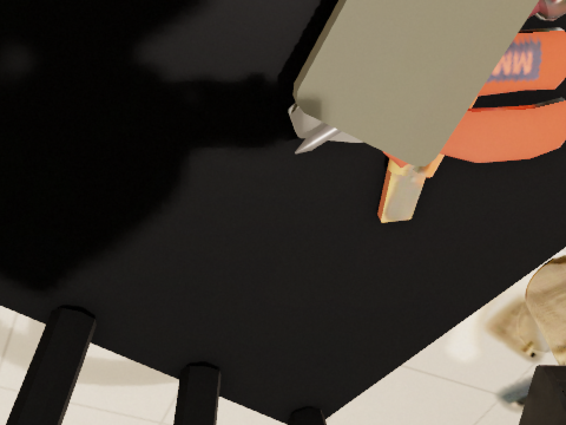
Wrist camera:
The orange handled pliers @ <515, 141> lie at a distance from pixel <560, 165> of about 2.4 inches.
The image puts the orange handled pliers @ <515, 141> at a depth of 12.4 inches.
Relative to pixel <50, 200>, pixel <191, 372> is further back by 3.0 inches.
Pixel <274, 121> lies at roughly 12.6 inches from the camera.
Pixel <274, 121> and pixel <484, 97> are 4.9 inches apart.
The distance from the camera to pixel <560, 165> is 13.9 inches.
Taking depth into account, pixel <307, 119> and pixel <50, 200> are 6.5 inches apart.
